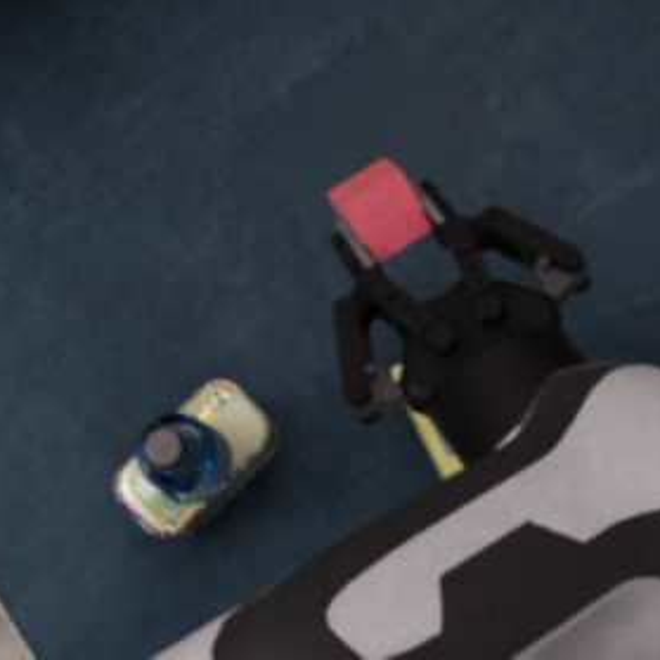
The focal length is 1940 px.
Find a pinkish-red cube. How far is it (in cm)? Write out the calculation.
Location: (377, 190)
Edge pixels: (352, 228), (413, 190)
Apparent size = sqrt((413 - 352)^2 + (228 - 190)^2) = 72 px
Actual size ≈ 3.5 cm
Depth = focal length * actual size / apparent size = 1940 * 3.5 / 72 = 94.3 cm
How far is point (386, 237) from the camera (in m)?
0.96
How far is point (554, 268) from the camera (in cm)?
93.2
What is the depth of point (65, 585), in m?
1.17
